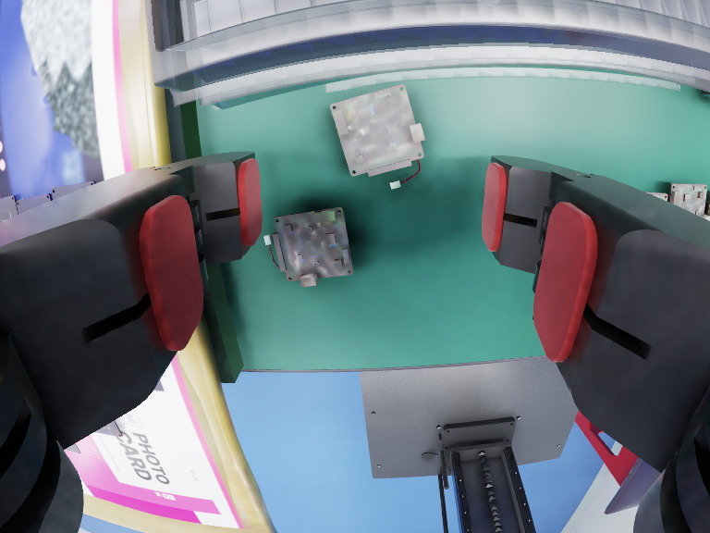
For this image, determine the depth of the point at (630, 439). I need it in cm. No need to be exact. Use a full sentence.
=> The depth at the point at (630, 439) is 5 cm.
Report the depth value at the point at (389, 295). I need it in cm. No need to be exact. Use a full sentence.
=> The distance between the lens and the point at (389, 295) is 22 cm.
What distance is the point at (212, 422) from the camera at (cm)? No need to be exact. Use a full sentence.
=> Measured from the camera, the point at (212, 422) is 23 cm away.
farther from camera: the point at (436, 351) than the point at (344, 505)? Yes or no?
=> No
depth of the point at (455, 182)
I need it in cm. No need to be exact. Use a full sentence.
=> In this image, the depth of the point at (455, 182) is roughly 19 cm.
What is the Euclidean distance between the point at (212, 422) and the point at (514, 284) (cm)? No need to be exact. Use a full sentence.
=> The point at (514, 284) lies at a distance from the point at (212, 422) of about 22 cm.
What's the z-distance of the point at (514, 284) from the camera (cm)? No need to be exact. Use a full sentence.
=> The photo places the point at (514, 284) at a depth of 22 cm.
